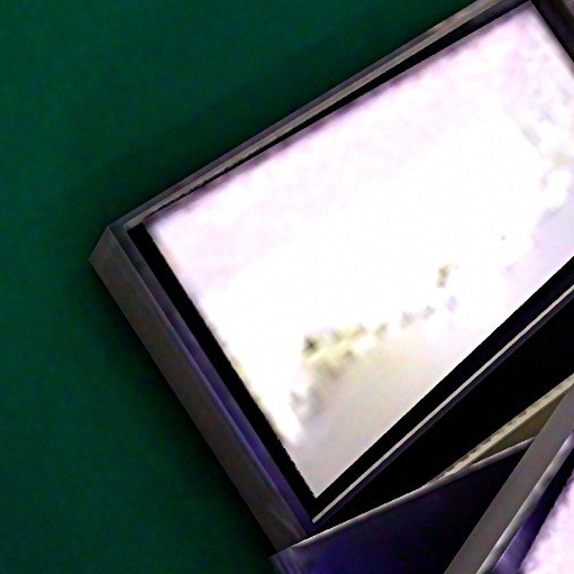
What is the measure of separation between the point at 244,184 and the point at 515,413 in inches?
4.47

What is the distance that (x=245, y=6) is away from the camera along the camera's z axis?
1.690 ft

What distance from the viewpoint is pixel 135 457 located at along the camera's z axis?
1.509ft

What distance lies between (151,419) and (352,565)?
86 mm

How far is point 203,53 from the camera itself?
505mm

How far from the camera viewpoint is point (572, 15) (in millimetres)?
514

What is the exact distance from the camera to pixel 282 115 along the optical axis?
19.97 inches

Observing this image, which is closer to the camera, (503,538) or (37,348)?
(503,538)

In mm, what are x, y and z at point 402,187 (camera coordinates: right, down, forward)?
(35, -30, 486)

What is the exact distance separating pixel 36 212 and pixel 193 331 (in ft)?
0.201

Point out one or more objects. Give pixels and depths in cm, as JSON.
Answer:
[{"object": "open box", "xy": [309, 318], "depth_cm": 46.2}, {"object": "dark shallow box", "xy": [415, 536], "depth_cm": 41.6}]

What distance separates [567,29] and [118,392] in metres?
0.190

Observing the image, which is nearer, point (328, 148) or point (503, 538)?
point (503, 538)

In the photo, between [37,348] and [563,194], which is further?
[563,194]

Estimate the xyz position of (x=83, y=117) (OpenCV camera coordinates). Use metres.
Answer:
(-0.062, -0.052, 0.487)

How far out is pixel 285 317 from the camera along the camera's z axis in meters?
0.460

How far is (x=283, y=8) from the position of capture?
519mm

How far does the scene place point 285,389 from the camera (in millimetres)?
453
